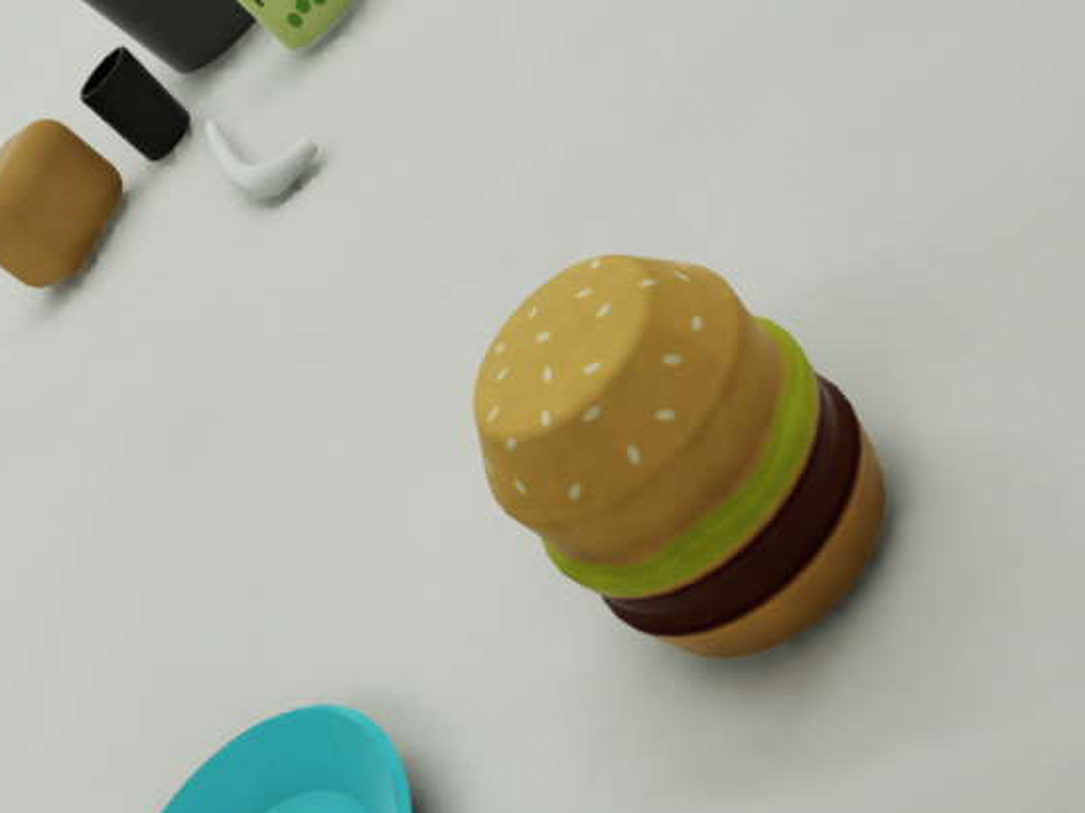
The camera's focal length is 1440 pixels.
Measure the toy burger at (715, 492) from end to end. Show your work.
Physical size ~ 6.9 cm
Edge pixels: (524, 301), (830, 607)
Size in pixels = sqrt((830 - 524)**2 + (607 - 301)**2) = 433 px
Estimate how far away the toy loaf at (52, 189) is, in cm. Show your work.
Physical size ~ 6.4 cm
Edge pixels: (4, 269), (82, 140)
Size in pixels = sqrt((82 - 4)**2 + (269 - 140)**2) = 151 px
Distance = focal length * physical size / size in pixels = 1440 * 6.4 / 151 = 61.0 cm
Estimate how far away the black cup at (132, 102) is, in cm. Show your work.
Physical size ~ 4.7 cm
Edge pixels: (96, 67), (175, 145)
Size in pixels = sqrt((175 - 96)**2 + (145 - 67)**2) = 111 px
Distance = focal length * physical size / size in pixels = 1440 * 4.7 / 111 = 61.0 cm
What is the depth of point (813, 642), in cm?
23.7
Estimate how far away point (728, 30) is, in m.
0.357
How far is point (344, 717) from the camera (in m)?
0.290
